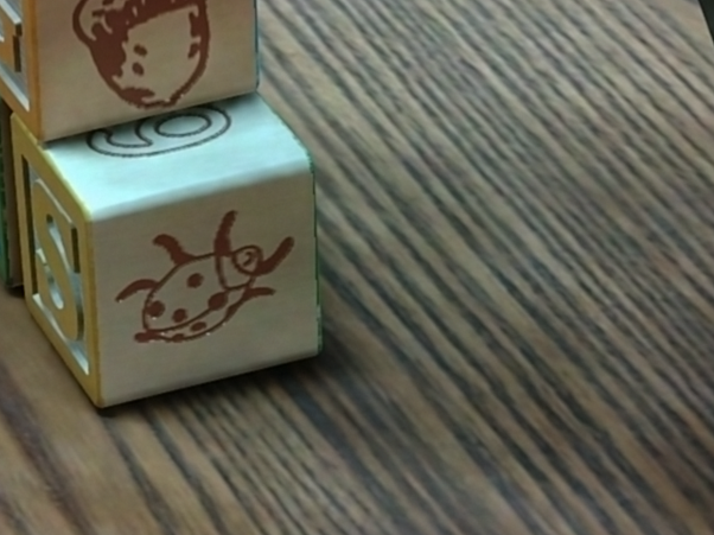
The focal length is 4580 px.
The ladybug alphabet block located at (139, 250) lies at roughly 22.2 in from the camera.
The depth of the point at (288, 390) is 22.7 in.
Straight-line distance, the ladybug alphabet block located at (139, 250) to the point at (209, 235): 0.4 in.
The point at (520, 518) and the point at (199, 44) are 2.9 in apart.
The distance from the point at (184, 403) to the point at (288, 390) is 0.5 in.
The z-distance from the camera to the point at (520, 518) is 21.6 in.
